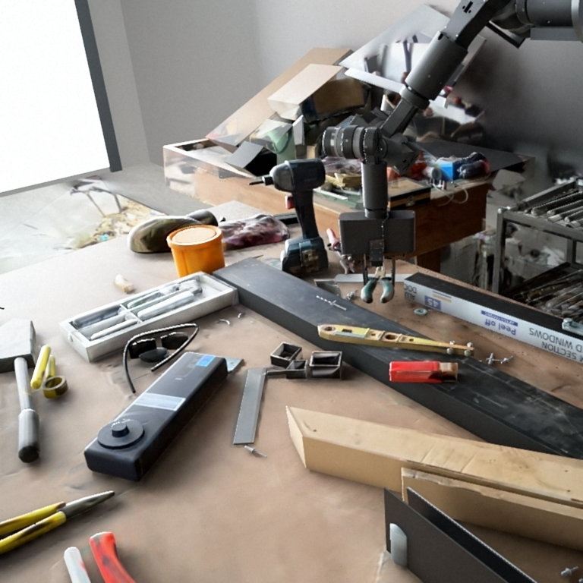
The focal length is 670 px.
Is it the case that the black profile at 418,531 lies farther from the camera than the patterned cloth at 270,225? (Y/N)

N

Is it the red utility knife at 108,562 or the spot at pixel 529,326 that's farther from the camera?

The spot at pixel 529,326

Tell me the distance from the camera to the spot at pixel 430,20. Answer in feet. Round it.

9 feet

In three-dimensional space, how far apart are the patterned cloth at 270,225 and the black profile at 418,531 (feet)? Round it.

4 feet

Compute the depth of the spot at pixel 146,499 in camera coordinates. Answer in feet. Round it.

3 feet

From where this photo was taken, how far away is the spot at pixel 566,152 (feet)? Round it.

8 feet

Find the depth of the spot at pixel 474,341. Answer in feet. Round it.

4 feet

From where this photo was taken, how far away is the spot at pixel 565,259 (feet)? Round it.

9 feet

